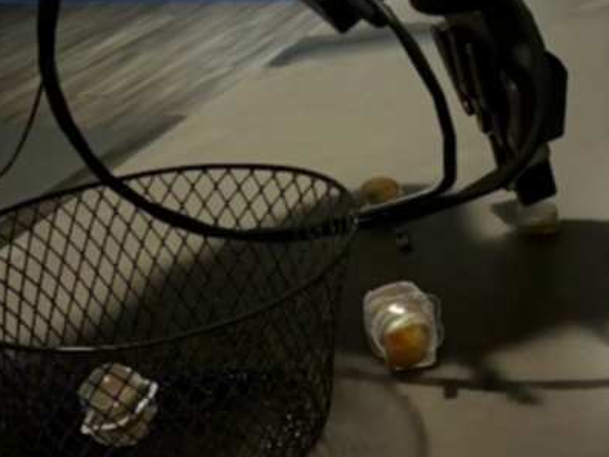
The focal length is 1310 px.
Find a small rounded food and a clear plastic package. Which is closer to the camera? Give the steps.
Small rounded food: at (548, 210), depth ≈ 76.4 cm
Clear plastic package: at (411, 321), depth ≈ 64.4 cm
Depths: 64.4 < 76.4
Closer: clear plastic package
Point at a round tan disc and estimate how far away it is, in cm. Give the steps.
Pixel: (381, 193)
Opposite edges: (360, 189), (398, 189)
Span in the image = 398 - 360 = 38 px
True span ≈ 2.3 cm
Depth = focal length · true span / span in the image = 1310 · 2.3 / 38 = 79.3 cm
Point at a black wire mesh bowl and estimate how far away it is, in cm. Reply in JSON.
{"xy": [344, 250], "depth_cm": 55.1}
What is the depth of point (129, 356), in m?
0.710
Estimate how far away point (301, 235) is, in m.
0.642
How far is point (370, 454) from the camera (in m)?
0.592
